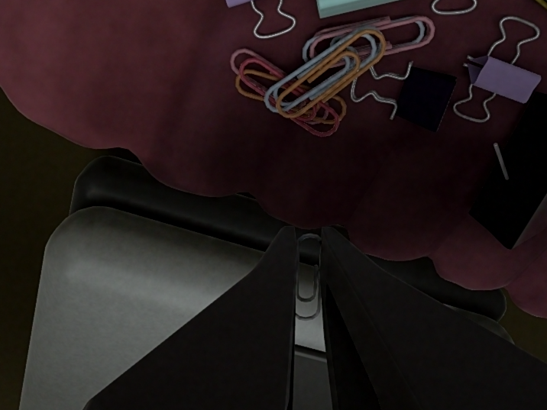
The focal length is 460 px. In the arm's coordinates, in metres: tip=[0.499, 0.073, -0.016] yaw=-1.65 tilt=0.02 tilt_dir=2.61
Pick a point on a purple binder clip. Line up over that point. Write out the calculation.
Purple binder clip: pixel (507, 76)
Where the gripper would land: (304, 204)
Error right in the picture ≈ 0.047 m
Error up in the picture ≈ 0.043 m
Picture right, in the arm's axes = (cos(yaw), sin(yaw)) = (cos(-1.65), sin(-1.65)) = (-0.079, -0.997)
Picture up, in the arm's axes = (-sin(yaw), cos(yaw)) = (0.997, -0.079)
Move = error right · picture right + error up · picture up = 0.047 · (-0.079, -0.997) + 0.043 · (0.997, -0.079) = (0.039, -0.050) m
Goal = tip + move = (0.499, 0.073) + (0.039, -0.050) = (0.538, 0.023) m
Distance to move = √(0.039² + (-0.050)²) = 0.063 m
Lined up before moving (within 0.02 m)? 0.063 ≥ 0.02, so no
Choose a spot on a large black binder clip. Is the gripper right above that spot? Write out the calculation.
Large black binder clip: pixel (544, 156)
Where the gripper would land: (304, 204)
Error right in the picture ≈ 0.058 m
Error up in the picture ≈ 0.024 m
Picture right, in the arm's axes = (cos(yaw), sin(yaw)) = (cos(-1.65), sin(-1.65)) = (-0.079, -0.997)
Picture up, in the arm's axes = (-sin(yaw), cos(yaw)) = (0.997, -0.079)
Move = error right · picture right + error up · picture up = 0.058 · (-0.079, -0.997) + 0.024 · (0.997, -0.079) = (0.019, -0.060) m
Goal = tip + move = (0.499, 0.073) + (0.019, -0.060) = (0.518, 0.013) m
Distance to move = √(0.019² + (-0.060)²) = 0.063 m
Lined up (within 0.02 m)? 0.063 ≥ 0.02, so no
